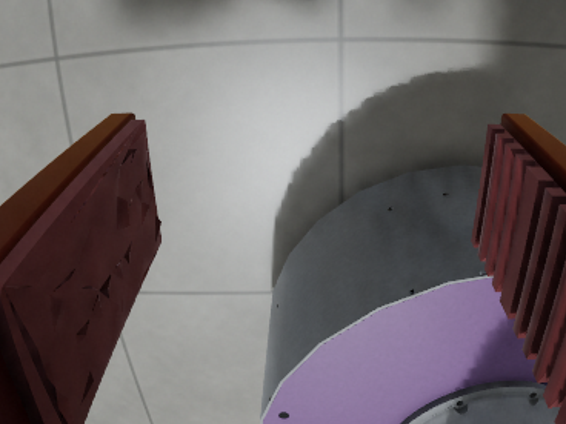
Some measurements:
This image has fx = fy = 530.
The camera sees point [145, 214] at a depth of 0.075 meters.
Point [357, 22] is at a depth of 0.646 meters.
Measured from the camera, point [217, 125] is 0.725 meters away.
